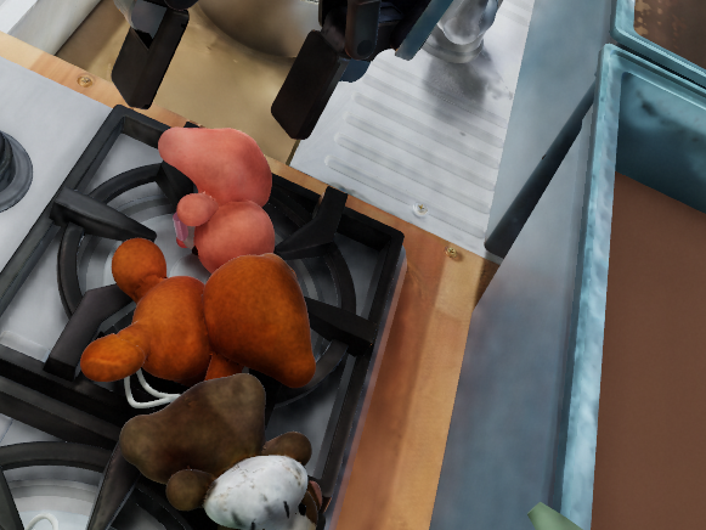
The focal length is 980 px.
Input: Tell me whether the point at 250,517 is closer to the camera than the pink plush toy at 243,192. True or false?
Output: true
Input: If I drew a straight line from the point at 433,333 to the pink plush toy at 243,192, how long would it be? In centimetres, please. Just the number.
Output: 11.7
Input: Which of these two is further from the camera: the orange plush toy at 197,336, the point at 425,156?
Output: point at 425,156
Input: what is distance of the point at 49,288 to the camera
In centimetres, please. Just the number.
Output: 35.6
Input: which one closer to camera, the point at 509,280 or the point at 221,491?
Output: point at 221,491
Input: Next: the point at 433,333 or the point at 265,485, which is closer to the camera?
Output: point at 265,485
